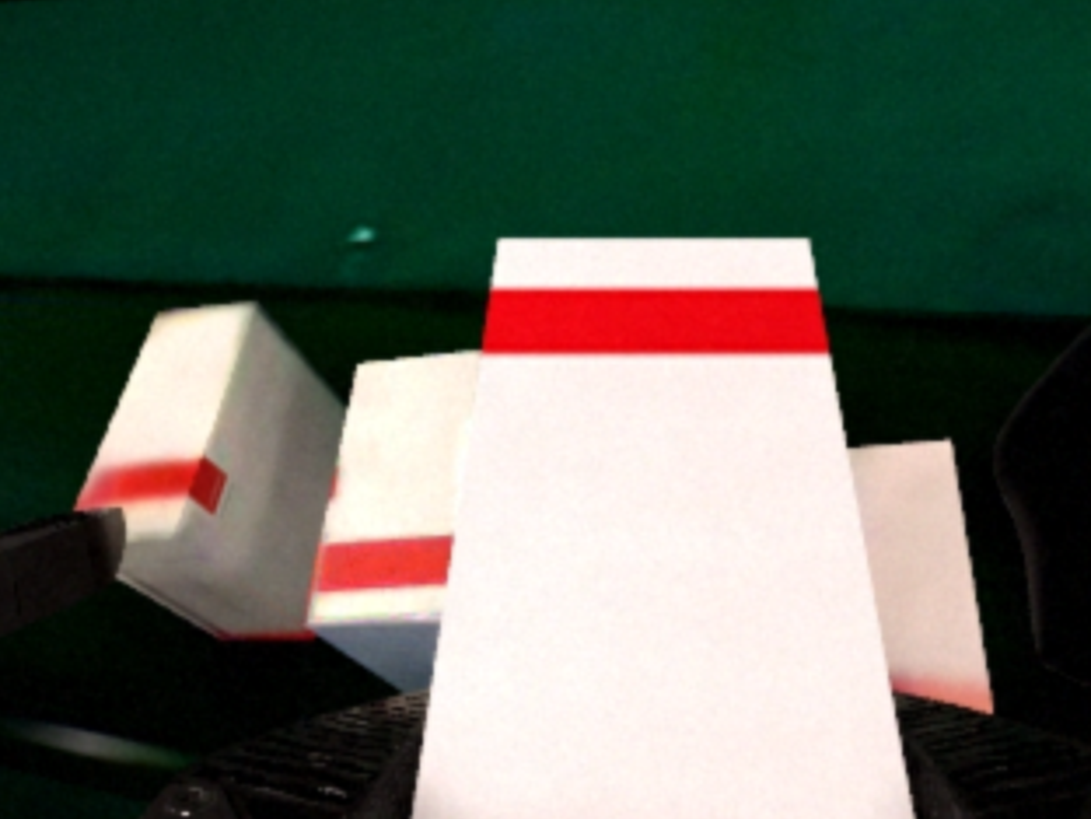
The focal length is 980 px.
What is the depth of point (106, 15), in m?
1.01
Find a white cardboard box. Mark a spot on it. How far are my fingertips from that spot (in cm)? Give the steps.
Where the fingertips would meet: pixel (657, 698), depth ≈ 17.4 cm
White cardboard box: pixel (624, 680), depth ≈ 13.2 cm
Ahead = object depth - fingertip depth = 13.2 - 17.4 = -4.2 cm
Right of the fingertips ≈ -0.5 cm
Down from the fingertips ≈ -1.7 cm
Total distance = √(ahead² + right² + down²) = √((-4.2)² + (-0.5)² + (-1.7)²) = 4.6 cm
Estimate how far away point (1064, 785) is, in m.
0.12
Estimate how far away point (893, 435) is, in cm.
53.8
